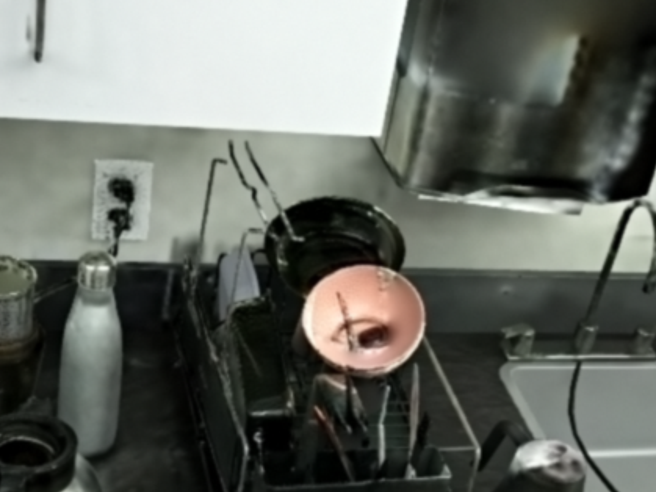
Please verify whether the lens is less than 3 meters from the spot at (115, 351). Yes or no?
Yes.
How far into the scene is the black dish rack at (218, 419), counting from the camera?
About 1.46 meters.
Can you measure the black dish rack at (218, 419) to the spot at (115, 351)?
About 0.14 meters.
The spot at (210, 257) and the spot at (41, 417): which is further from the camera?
The spot at (210, 257).
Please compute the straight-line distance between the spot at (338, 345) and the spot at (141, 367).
About 0.29 meters.
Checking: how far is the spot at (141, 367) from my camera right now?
About 1.71 meters.
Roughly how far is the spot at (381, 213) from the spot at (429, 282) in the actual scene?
About 0.28 meters.
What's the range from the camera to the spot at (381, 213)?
About 1.60 meters.
